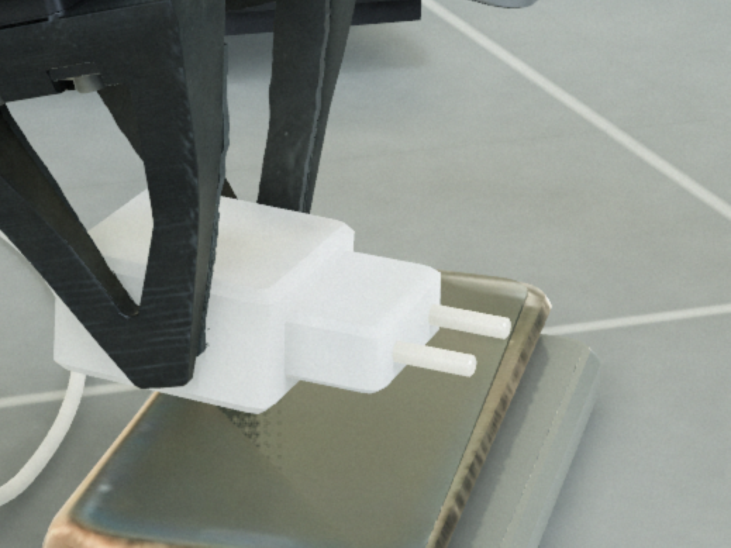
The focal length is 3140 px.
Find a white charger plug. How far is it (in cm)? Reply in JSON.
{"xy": [338, 326], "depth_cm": 57.5}
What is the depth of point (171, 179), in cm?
55.5
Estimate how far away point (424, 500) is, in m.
0.605
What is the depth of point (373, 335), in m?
0.573
